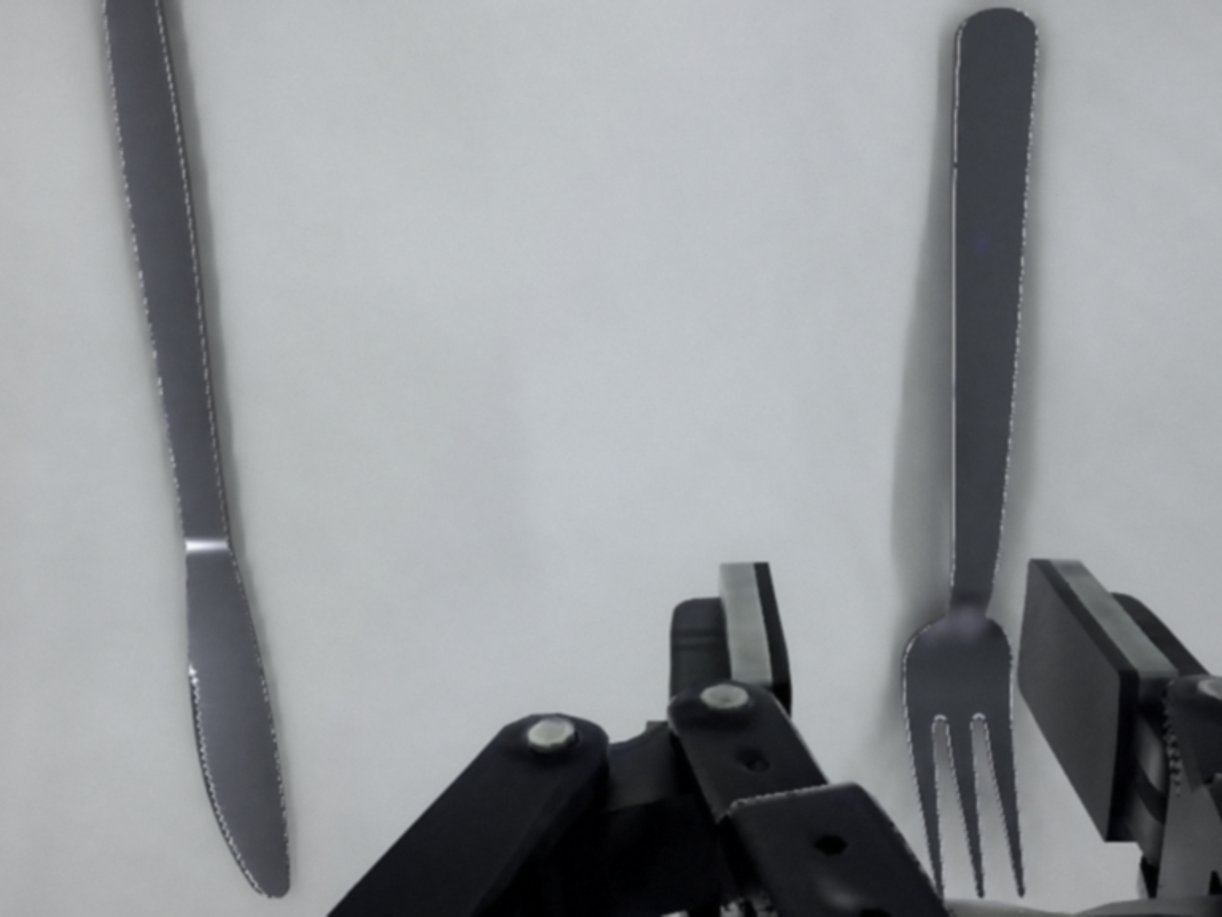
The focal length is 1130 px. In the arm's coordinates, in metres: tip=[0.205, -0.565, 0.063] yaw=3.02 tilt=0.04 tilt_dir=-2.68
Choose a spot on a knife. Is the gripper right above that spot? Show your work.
Knife: at (134, 53)
Where the gripper would land: (805, 456)
Gap right in the image ≈ -0.130 m
Gap up in the image ≈ 0.086 m
Image right, in the arm's axes = (cos(yaw), sin(yaw)) = (cos(3.02), sin(3.02)) = (-0.993, 0.121)
Image up, in the arm's axes = (-sin(yaw), cos(yaw)) = (-0.121, -0.993)
Move = gap right × image right + gap up × image up = -0.130 × (-0.993, 0.121) + 0.086 × (-0.121, -0.993) = (0.119, -0.101) m
Goal = tip + move = (0.205, -0.565) + (0.119, -0.101) = (0.324, -0.666) m
Length of the move = √(0.119² + (-0.101)²) = 0.156 m
Lined up (within 0.02 m)? 0.156 ≥ 0.02, so no
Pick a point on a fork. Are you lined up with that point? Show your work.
Fork: at (984, 274)
Where the gripper would land: (805, 456)
Gap right in the image ≈ 0.035 m
Gap up in the image ≈ 0.040 m
Image right, in the arm's axes = (cos(yaw), sin(yaw)) = (cos(3.02), sin(3.02)) = (-0.993, 0.121)
Image up, in the arm's axes = (-sin(yaw), cos(yaw)) = (-0.121, -0.993)
Move = gap right × image right + gap up × image up = 0.035 × (-0.993, 0.121) + 0.040 × (-0.121, -0.993) = (-0.040, -0.035) m
Goal = tip + move = (0.205, -0.565) + (-0.040, -0.035) = (0.165, -0.600) m
Length of the move = √((-0.040)² + (-0.035)²) = 0.053 m
Lined up (within 0.02 m)? 0.053 ≥ 0.02, so no
